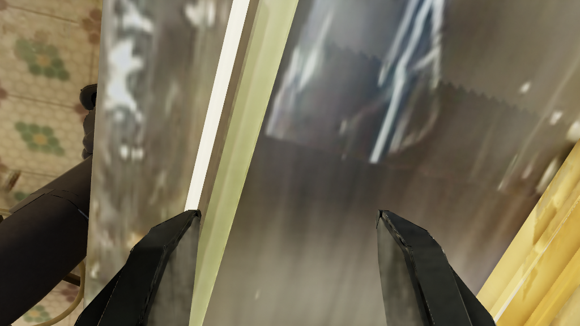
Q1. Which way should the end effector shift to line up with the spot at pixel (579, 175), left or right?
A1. right

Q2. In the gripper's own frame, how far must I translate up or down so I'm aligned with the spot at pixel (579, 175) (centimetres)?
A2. 6.1 down

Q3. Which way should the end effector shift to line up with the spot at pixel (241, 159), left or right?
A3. left

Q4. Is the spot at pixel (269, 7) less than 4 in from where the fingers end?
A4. yep

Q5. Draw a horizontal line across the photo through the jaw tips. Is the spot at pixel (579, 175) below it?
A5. nope

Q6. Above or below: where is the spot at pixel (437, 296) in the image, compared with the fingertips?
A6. below

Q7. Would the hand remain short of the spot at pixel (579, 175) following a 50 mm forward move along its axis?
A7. yep

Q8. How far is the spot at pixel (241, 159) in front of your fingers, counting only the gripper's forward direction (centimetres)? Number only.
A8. 2.4

